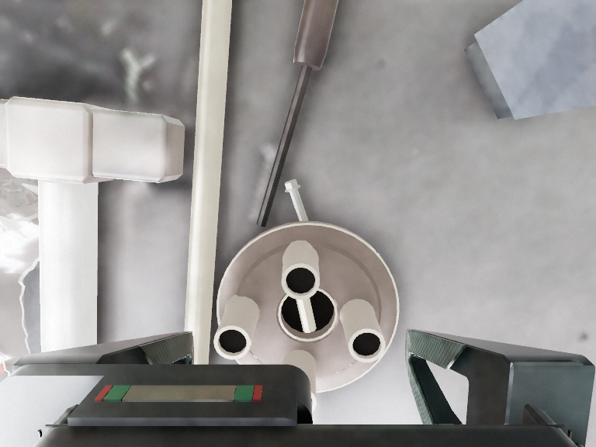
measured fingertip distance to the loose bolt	7.1 cm
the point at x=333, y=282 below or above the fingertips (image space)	above
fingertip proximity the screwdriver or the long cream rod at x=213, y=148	the long cream rod
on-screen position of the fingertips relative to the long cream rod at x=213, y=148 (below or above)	below
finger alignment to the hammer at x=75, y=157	left: 9.6 cm, up: 8.2 cm
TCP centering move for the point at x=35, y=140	left: 11.2 cm, up: 8.9 cm
